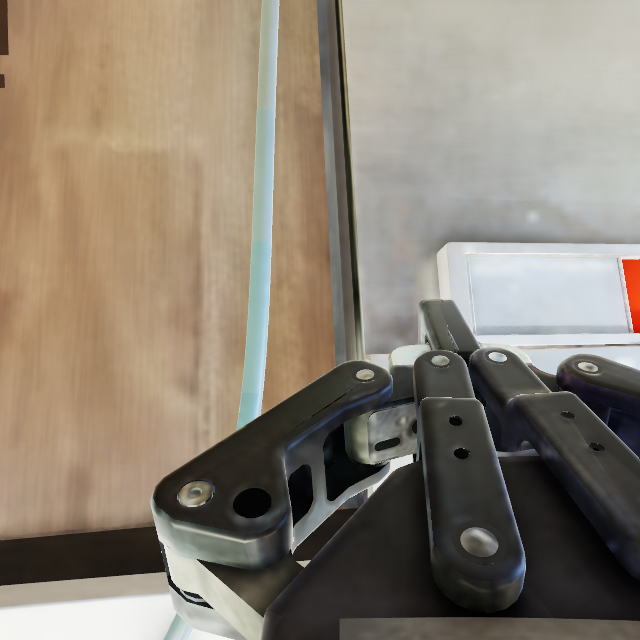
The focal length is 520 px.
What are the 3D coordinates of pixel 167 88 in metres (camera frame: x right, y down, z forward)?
(-0.080, -0.121, 0.274)

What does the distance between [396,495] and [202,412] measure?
0.169 m

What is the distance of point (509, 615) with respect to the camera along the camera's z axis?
0.215 ft

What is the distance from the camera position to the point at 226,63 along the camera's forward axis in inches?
11.13

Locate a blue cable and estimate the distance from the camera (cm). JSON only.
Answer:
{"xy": [254, 352], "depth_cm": 21.5}

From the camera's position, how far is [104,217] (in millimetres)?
254

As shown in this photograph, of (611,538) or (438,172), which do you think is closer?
(611,538)

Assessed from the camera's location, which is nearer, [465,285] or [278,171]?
[465,285]

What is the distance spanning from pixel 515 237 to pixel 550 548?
21.9 cm

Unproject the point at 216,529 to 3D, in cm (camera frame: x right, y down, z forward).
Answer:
(-1.6, 3.2, 8.0)

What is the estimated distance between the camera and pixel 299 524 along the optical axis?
105 millimetres

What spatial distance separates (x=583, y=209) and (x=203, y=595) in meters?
0.270

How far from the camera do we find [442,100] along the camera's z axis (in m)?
0.283

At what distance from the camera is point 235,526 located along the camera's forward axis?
7.9 centimetres

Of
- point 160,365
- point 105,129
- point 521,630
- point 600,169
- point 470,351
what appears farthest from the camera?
point 600,169

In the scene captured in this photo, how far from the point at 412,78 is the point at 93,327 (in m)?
0.209

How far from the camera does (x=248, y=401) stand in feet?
0.692

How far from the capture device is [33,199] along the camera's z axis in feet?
0.823
